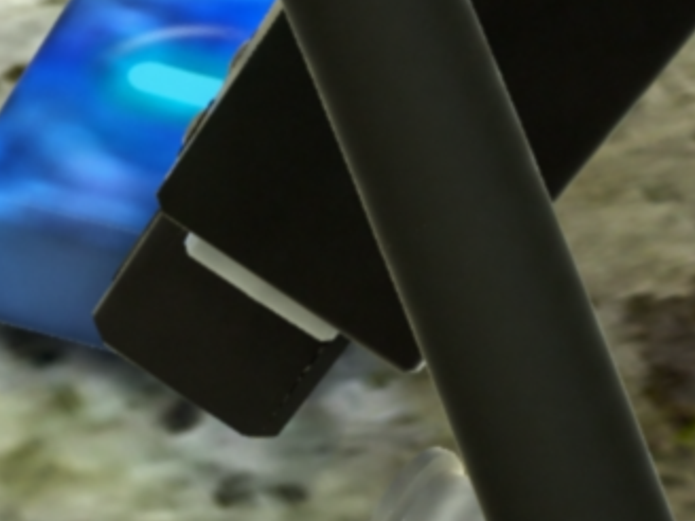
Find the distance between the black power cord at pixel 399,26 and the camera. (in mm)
183

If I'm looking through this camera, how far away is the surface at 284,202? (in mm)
320

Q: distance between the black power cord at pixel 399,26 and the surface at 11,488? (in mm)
221

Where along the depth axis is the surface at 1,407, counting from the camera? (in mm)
408

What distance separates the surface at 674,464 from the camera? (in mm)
405

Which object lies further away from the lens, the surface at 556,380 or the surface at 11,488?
surface at 11,488

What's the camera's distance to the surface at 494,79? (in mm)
185

